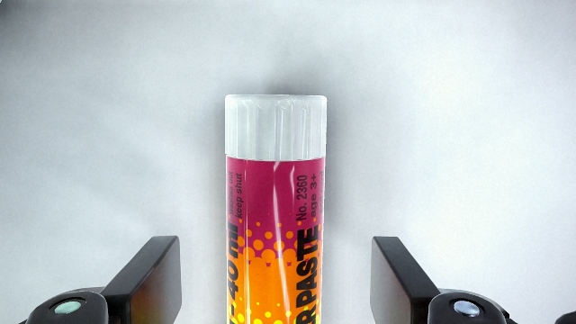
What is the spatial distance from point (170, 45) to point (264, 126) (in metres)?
0.049

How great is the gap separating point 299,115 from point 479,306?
2.38 inches

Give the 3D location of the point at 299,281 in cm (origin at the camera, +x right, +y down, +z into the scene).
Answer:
(0.3, 3.3, 11.5)

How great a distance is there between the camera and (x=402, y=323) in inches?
3.31

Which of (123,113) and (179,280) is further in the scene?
(123,113)

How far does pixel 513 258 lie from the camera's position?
0.143 m

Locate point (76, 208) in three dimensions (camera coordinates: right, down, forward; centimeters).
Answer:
(-7.2, 1.6, 14.0)

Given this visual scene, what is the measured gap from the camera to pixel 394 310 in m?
0.090

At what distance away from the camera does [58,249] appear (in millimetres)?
142

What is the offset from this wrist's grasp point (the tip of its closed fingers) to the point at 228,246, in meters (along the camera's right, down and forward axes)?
(-0.014, -0.005, 0.001)

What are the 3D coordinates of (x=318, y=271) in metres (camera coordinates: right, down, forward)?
(0.009, 0.032, 0.120)

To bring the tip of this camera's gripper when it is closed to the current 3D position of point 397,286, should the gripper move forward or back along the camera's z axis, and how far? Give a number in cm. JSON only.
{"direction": "back", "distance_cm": 3.2}

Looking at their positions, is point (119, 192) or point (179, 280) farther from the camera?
point (119, 192)

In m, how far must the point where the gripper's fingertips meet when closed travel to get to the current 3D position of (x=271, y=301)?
0.011

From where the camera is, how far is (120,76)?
0.134 m

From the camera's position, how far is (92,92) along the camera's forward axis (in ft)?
0.441

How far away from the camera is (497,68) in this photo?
13.3 cm

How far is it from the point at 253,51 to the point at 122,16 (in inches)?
1.68

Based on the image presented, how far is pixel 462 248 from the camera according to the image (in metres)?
0.142

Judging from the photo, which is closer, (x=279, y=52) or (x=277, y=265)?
(x=277, y=265)

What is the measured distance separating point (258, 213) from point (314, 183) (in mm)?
17

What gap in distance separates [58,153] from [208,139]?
5.0cm

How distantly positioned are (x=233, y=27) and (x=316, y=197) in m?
0.061

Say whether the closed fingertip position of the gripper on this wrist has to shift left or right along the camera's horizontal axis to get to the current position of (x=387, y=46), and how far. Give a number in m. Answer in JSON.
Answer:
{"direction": "right", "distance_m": 0.035}

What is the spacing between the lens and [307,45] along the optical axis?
132 millimetres
